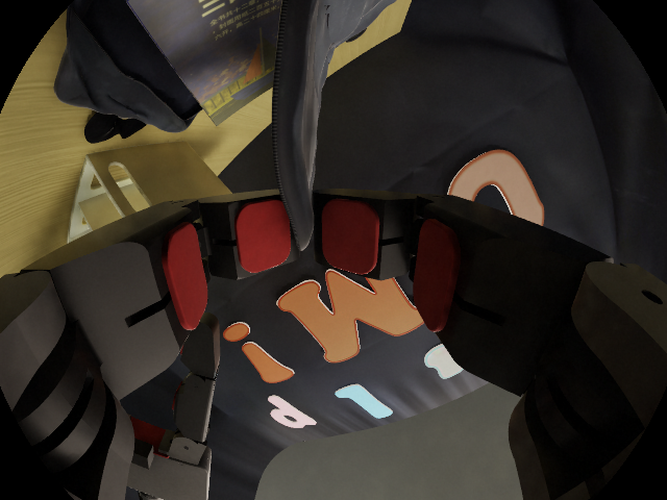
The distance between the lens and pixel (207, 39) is 0.12 m.
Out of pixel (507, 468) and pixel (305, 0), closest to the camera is pixel (305, 0).
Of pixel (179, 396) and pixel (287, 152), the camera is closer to pixel (287, 152).
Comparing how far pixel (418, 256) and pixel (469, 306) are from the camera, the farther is pixel (418, 256).
